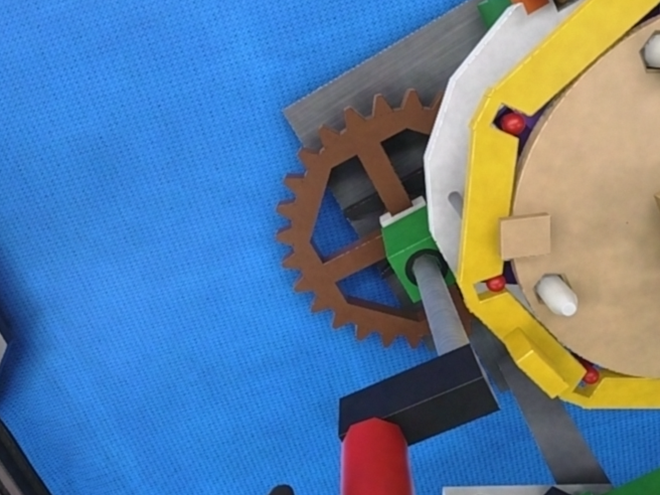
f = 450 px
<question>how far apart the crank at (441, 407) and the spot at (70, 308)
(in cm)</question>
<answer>I'd say 24.0 centimeters.</answer>
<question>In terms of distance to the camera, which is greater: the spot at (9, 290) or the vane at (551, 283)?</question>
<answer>The spot at (9, 290) is the farther one.</answer>
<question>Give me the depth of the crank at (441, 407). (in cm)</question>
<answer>Depth: 12.1 centimeters.</answer>
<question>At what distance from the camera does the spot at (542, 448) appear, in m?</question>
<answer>0.217 meters from the camera.</answer>
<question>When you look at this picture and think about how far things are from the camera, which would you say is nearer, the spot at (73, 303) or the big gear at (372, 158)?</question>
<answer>the big gear at (372, 158)</answer>
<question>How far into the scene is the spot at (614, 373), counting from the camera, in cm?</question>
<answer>Maybe 15.2 centimeters.</answer>
